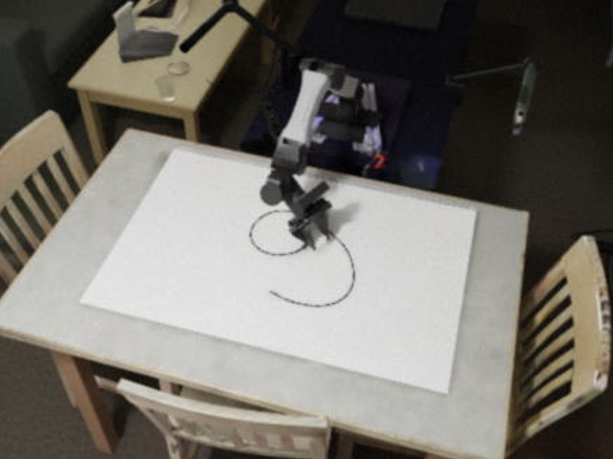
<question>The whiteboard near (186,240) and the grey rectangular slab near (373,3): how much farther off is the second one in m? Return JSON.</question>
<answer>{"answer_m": 0.86}</answer>
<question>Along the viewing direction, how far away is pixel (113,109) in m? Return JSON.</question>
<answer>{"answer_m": 3.41}</answer>
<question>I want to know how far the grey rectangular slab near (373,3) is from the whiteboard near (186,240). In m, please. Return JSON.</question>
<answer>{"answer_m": 1.37}</answer>
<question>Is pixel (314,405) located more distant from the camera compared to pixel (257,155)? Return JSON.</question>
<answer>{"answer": false}</answer>
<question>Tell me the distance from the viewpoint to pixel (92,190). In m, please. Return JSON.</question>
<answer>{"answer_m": 1.95}</answer>
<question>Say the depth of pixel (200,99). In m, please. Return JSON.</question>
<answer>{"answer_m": 2.76}</answer>
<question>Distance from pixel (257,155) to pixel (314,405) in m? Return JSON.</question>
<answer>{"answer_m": 0.87}</answer>
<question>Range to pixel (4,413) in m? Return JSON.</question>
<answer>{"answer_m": 2.31}</answer>
